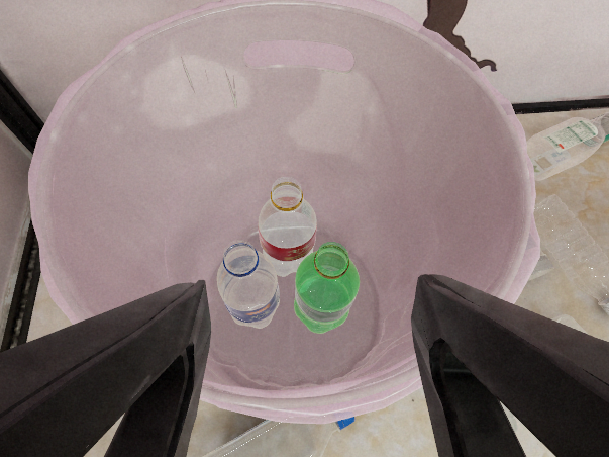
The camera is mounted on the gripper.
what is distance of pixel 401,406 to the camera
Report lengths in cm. approx. 41.8 cm
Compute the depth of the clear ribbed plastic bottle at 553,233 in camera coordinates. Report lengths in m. approx. 0.474 m
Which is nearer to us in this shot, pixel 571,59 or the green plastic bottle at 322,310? the green plastic bottle at 322,310
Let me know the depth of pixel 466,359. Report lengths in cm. approx. 5.2 cm
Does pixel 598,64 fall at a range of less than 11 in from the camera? no
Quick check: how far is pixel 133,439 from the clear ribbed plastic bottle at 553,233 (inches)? approx. 21.0 in
